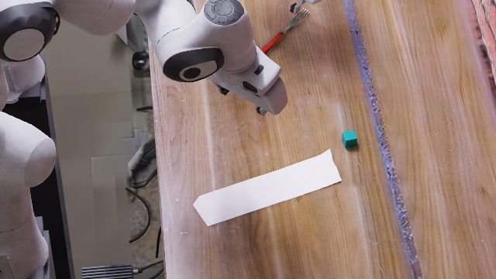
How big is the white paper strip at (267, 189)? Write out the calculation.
Physical size: about 30.3 cm
Edge pixels: (199, 214), (334, 165)
Size in the image = sqrt((334 - 199)^2 + (214 - 165)^2) = 144 px
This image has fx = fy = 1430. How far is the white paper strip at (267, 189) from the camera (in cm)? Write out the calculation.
Distance = focal length * physical size / size in the image = 1430 * 30.3 / 144 = 300.9 cm
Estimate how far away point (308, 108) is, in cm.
305.9
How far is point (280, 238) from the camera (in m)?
2.824
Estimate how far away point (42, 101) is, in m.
3.076
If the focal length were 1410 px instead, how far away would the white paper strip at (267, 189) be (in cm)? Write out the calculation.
Distance = focal length * physical size / size in the image = 1410 * 30.3 / 144 = 296.7 cm
